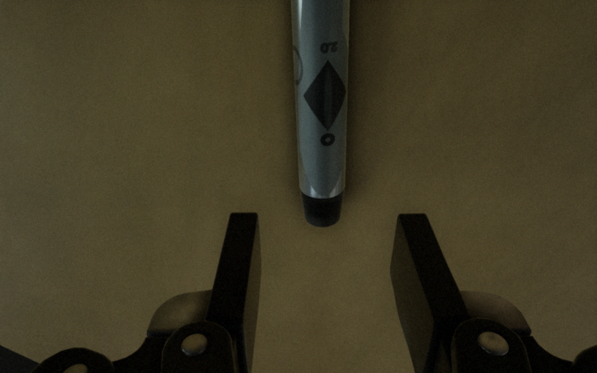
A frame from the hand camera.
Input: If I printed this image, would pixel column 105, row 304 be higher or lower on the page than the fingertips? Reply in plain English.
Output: Pixel column 105, row 304 is lower in the image.
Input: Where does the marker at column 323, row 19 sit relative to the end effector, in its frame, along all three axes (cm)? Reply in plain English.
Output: The move is 0.2 centimetres left, 5.5 centimetres up and 1.8 centimetres forward.
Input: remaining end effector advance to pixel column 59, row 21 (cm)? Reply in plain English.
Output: 3.4 centimetres forward.
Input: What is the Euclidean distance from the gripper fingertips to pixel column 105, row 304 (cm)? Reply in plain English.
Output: Around 11.9 centimetres to pixel column 105, row 304.
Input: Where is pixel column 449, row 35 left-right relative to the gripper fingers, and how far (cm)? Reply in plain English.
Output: It comes to 3.6 centimetres right.
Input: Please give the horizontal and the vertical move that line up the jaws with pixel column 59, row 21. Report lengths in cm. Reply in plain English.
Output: It needs 7.6 centimetres left and 5.1 centimetres up.
